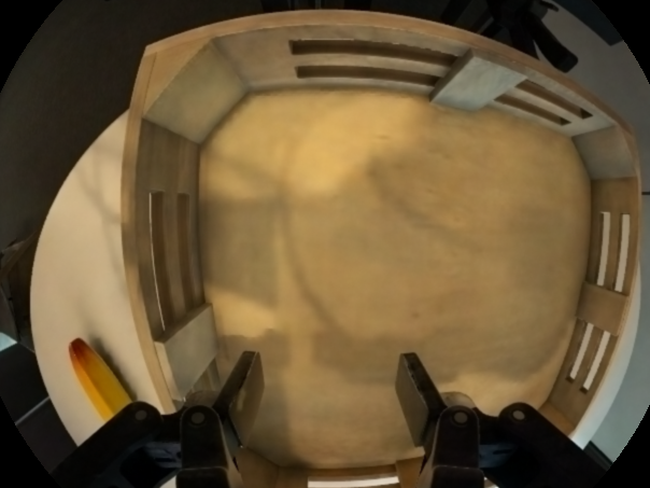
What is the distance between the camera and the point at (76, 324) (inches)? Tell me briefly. 5.4 inches.
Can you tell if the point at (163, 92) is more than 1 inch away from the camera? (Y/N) Y
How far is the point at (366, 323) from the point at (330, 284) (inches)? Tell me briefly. My estimate is 1.1 inches.
